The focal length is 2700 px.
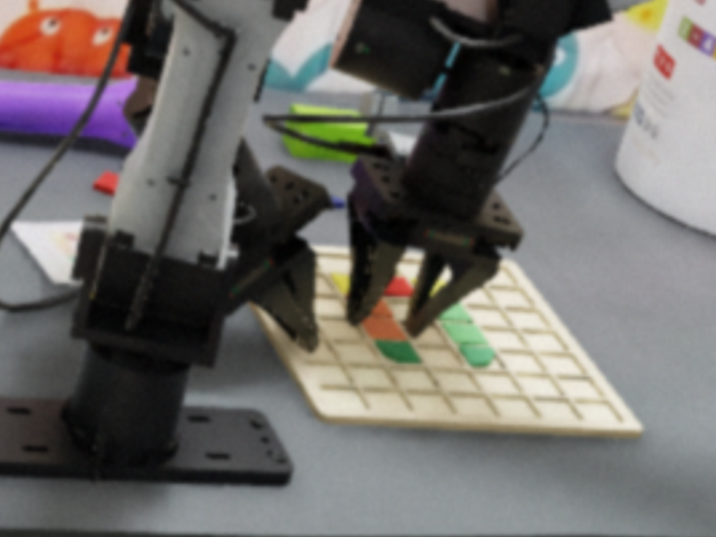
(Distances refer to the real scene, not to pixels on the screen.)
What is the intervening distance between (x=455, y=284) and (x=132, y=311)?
295 millimetres

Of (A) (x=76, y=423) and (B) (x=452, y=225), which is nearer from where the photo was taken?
(A) (x=76, y=423)

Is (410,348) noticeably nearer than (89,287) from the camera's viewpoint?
No

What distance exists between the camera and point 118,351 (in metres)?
1.50

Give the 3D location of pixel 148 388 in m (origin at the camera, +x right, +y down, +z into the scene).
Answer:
(-0.116, 0.067, 1.494)

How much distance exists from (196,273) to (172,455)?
11.8 cm

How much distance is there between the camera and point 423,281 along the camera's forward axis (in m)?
1.76

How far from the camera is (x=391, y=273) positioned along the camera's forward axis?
1.70m

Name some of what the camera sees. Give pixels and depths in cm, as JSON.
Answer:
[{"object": "wooden grid board", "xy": [353, 375], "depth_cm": 168.8}]

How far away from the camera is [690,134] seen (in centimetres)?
203.4

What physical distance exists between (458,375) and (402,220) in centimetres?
11.5

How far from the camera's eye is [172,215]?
4.721 feet

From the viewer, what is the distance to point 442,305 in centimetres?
173.5

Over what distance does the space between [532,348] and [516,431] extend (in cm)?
11.2

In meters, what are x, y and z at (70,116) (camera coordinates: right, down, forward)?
(-0.200, -0.106, 1.885)

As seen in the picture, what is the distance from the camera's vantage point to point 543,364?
69.69 inches

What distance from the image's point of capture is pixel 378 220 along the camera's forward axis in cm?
169.7

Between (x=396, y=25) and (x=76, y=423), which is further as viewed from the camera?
(x=396, y=25)
